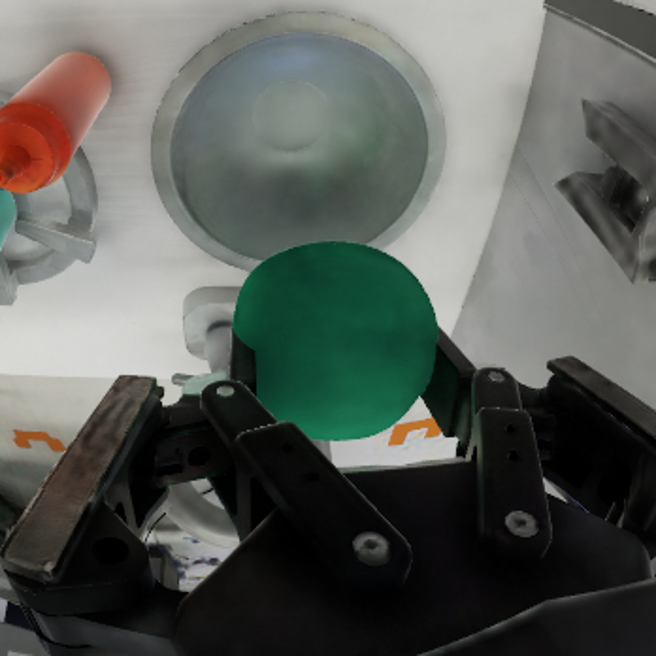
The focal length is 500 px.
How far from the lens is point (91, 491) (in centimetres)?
7.5

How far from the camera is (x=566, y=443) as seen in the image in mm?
131

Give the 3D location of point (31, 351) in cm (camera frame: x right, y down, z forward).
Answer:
(-22.7, 2.3, 34.2)

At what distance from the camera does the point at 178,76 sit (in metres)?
0.214

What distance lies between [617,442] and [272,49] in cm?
25.6

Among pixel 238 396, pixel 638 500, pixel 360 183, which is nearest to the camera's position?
pixel 638 500

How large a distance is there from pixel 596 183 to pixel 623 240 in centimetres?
3.4

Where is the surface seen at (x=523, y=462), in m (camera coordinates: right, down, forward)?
(0.038, 0.026, 0.090)

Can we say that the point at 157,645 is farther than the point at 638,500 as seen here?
No

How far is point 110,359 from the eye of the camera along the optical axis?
35.9 cm

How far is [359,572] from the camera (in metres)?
0.067

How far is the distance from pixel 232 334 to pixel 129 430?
0.061 m

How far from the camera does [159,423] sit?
105mm

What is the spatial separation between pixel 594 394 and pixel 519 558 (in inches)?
2.27

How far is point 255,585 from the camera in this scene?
70mm

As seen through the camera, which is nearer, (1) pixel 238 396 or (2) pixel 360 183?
(1) pixel 238 396

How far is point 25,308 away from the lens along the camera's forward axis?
1.015 feet
